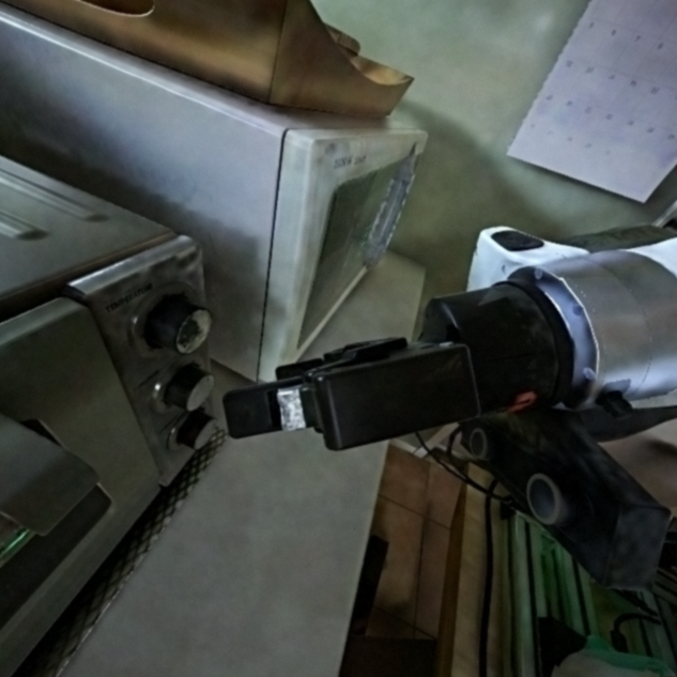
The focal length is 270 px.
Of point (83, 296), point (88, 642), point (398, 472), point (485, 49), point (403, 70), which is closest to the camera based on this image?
point (83, 296)

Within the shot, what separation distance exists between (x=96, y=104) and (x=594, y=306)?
14.63 inches

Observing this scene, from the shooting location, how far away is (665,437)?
926 mm

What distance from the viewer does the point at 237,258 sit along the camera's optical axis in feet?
0.846

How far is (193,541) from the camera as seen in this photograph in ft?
0.844

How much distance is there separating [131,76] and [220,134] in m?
0.078

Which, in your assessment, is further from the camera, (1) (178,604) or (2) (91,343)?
(1) (178,604)

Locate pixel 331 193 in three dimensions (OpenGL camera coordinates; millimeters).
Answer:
(-6, 121, -228)

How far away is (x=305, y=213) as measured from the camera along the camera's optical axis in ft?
0.683

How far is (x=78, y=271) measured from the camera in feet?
0.371

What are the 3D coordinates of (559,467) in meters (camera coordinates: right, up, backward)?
(0.114, -0.066, -0.141)

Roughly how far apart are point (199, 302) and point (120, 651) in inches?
10.42

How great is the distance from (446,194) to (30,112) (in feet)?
2.445

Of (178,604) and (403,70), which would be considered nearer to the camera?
(178,604)

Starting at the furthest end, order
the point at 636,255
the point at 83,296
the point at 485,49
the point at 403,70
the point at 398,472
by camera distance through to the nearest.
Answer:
1. the point at 398,472
2. the point at 403,70
3. the point at 485,49
4. the point at 636,255
5. the point at 83,296

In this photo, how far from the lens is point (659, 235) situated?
0.182 m

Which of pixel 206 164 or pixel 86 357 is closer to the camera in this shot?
pixel 86 357

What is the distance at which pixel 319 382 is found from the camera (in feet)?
0.312

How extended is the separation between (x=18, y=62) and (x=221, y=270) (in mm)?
224

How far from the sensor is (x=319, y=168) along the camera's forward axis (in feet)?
0.632

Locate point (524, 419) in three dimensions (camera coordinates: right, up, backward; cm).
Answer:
(11.4, -4.9, -16.8)

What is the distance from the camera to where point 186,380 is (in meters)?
0.183

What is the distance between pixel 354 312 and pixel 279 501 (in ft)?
1.219
